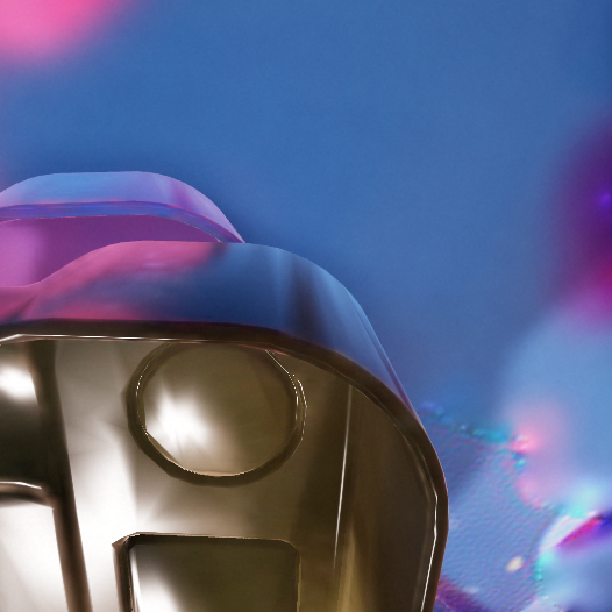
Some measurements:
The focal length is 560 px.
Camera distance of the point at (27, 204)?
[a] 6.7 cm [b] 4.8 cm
[b] 4.8 cm

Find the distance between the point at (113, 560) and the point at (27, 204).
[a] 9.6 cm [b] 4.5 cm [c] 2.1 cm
[b] 4.5 cm

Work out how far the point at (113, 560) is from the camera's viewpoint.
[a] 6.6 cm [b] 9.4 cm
[a] 6.6 cm

